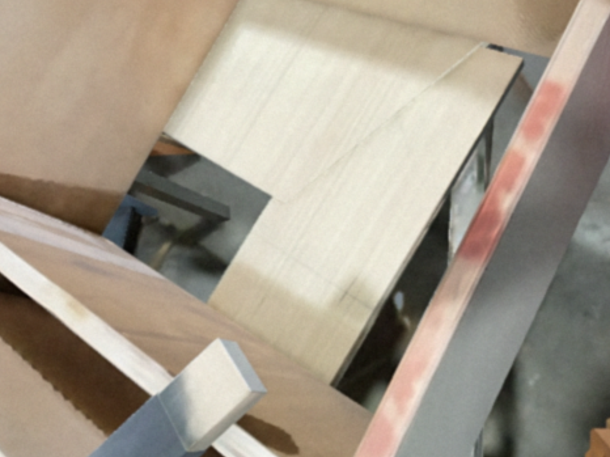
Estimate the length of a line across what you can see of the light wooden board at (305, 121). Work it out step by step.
True size: about 25.9 cm
Endpoints: (264, 192), (370, 13)
Apparent size = sqrt((370 - 264)^2 + (192 - 13)^2) = 208 px
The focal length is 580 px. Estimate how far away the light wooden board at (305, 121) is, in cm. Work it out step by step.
Depth = focal length * true size / apparent size = 580 * 25.9 / 208 = 72.2 cm
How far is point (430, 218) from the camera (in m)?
0.611
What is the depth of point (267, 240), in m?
0.675
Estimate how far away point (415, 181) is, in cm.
63.0
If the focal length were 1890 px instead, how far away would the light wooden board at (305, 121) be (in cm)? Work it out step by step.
Depth = focal length * true size / apparent size = 1890 * 25.9 / 208 = 235.3 cm
